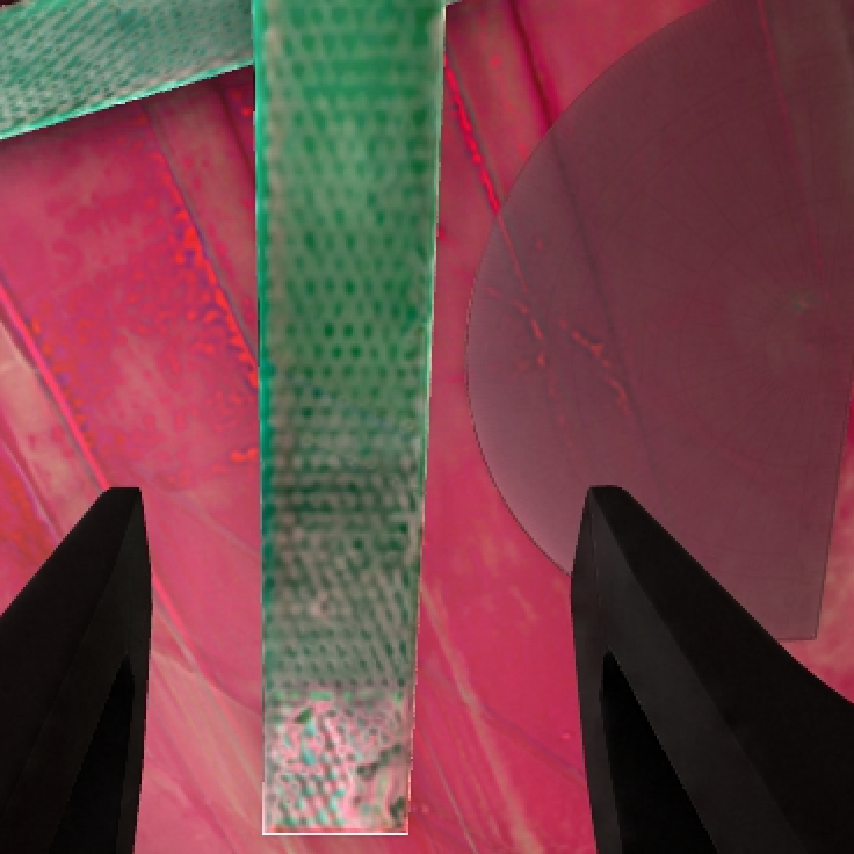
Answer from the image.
How much further along its pointing direction must the tool tip go to reach the level of the green strip at column 314, row 261, in centimetres? Digits only.
=> 0.7
distance left right from fingers to the green strip at column 314, row 261, in centimetres?
=> 0.4 left
Along the approach vector, what's the offset from the TCP to pixel column 337, row 31, in centimetres? Digits only.
=> 1.3
By how much, and which way, is pixel column 337, row 31 off to the side of the gripper, in centimetres?
=> 0.3 left
